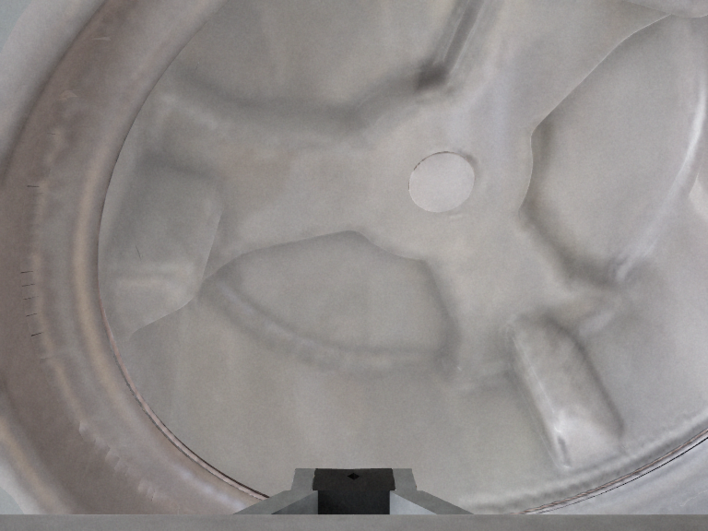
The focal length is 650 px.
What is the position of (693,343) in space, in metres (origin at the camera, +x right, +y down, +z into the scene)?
(0.136, 0.031, 0.261)

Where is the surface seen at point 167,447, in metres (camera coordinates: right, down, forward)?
(-0.060, 0.059, 0.211)

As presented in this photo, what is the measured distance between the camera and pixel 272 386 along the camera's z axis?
284mm

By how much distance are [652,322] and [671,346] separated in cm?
1.5

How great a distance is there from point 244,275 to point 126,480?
0.105 metres

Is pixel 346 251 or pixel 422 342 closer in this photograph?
pixel 346 251

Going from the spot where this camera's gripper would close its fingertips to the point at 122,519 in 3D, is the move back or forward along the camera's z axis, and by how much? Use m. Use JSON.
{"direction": "back", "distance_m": 0.055}

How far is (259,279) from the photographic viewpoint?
28.9 cm

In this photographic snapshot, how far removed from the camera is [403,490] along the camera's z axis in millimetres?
146

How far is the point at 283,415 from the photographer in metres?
0.276

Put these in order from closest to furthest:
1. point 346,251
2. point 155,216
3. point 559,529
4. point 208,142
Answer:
point 559,529 → point 155,216 → point 208,142 → point 346,251

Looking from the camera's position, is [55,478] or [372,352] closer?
[55,478]

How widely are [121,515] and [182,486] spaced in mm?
110

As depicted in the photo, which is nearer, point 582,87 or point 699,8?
point 699,8

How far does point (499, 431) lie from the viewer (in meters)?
0.293

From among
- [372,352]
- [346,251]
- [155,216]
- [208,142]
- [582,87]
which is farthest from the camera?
[372,352]

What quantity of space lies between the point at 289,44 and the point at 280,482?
162mm

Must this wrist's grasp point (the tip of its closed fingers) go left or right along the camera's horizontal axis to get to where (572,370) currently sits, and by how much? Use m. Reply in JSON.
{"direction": "right", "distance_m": 0.092}

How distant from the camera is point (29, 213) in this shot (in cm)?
15.0

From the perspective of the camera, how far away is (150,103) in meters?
0.218

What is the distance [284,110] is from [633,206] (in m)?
0.160

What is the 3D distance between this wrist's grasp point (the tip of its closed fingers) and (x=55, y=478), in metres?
0.082

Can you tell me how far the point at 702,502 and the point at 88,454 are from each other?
221mm

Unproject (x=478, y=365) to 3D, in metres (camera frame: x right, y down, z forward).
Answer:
(0.060, 0.048, 0.312)

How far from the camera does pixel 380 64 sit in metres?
0.239

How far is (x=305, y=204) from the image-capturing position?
251 millimetres

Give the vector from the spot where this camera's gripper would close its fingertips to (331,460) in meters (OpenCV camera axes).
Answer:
(-0.009, 0.023, 0.106)
